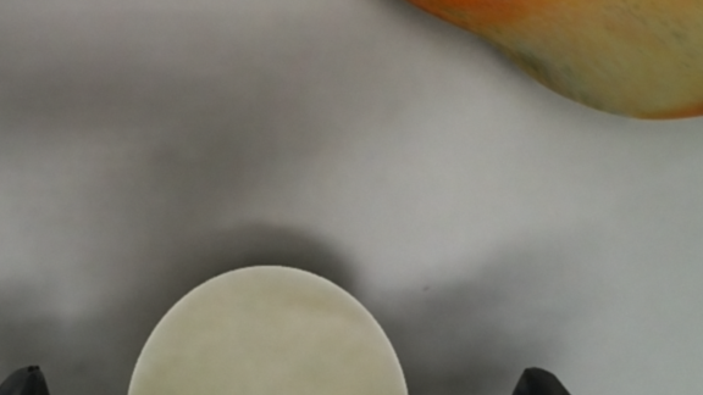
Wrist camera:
Input: distance from camera to the point at (322, 131)? Answer in mm. Use a full sentence.
Output: The point at (322, 131) lies at roughly 102 mm from the camera.
Input: What's the camera depth reading for the point at (421, 112)? Answer in mm. Use a full sentence.
Output: The depth at the point at (421, 112) is 105 mm.
Input: Is the point at (400, 270) located more distant from the camera compared to the point at (276, 156)?
Output: Yes
Input: Say how far the point at (322, 131) is from the point at (276, 156). Answer in mm. Use a full sentence.
Output: The actual distance between the point at (322, 131) and the point at (276, 156) is close to 9 mm.
Input: The point at (367, 4) is how far from the camera? Answer in mm. Use a full sentence.
Output: The camera sees the point at (367, 4) at a depth of 90 mm.
Input: Checking: how far is the point at (364, 380) from my camera right now? Answer in mm. Use a full sentence.
Output: Relative to the camera, the point at (364, 380) sits at a depth of 88 mm.
Input: Depth reading at the point at (283, 290)? Answer in mm. Use a full sentence.
Output: Along the camera's viewing axis, the point at (283, 290) is 92 mm out.
